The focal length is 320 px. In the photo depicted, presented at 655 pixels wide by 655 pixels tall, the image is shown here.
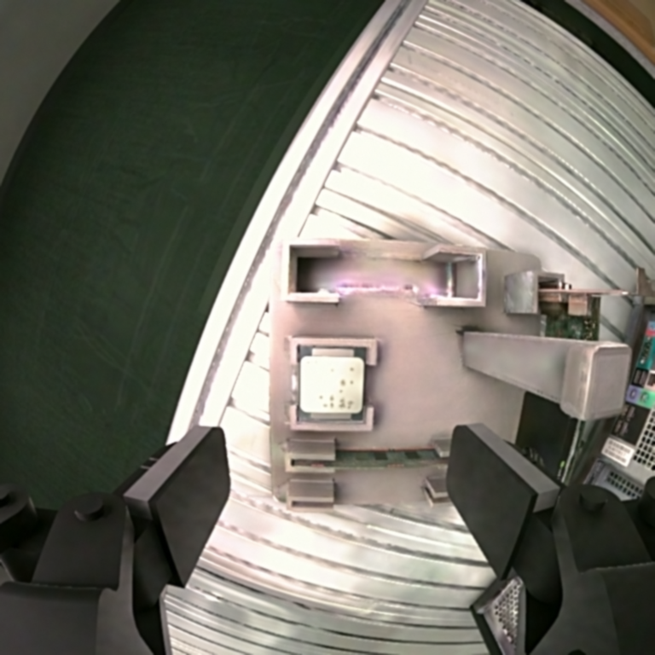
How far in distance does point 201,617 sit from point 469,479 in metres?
0.412

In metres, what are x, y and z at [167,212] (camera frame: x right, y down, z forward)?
(-0.591, -0.424, 1.040)

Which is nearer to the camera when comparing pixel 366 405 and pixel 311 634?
pixel 366 405

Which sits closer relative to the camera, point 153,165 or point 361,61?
point 361,61

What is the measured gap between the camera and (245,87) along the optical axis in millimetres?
1007

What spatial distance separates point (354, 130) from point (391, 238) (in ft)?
0.321

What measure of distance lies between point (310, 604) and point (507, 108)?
535 mm

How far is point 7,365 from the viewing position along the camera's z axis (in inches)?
42.47

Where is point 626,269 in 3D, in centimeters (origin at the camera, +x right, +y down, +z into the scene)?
(31.3, -6.1, 23.1)

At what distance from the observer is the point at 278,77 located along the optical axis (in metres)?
1.005

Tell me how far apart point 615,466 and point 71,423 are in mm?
1718

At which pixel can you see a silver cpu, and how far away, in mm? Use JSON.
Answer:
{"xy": [319, 371], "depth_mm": 213}

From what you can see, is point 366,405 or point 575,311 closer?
point 575,311

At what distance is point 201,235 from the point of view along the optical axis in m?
1.047

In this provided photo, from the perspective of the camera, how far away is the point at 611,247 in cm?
23.0

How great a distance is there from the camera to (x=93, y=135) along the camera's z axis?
1011 mm

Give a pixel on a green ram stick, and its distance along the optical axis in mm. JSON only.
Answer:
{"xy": [414, 460], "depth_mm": 211}

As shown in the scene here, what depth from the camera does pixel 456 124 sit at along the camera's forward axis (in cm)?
22.4

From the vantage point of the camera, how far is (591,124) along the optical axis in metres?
0.221
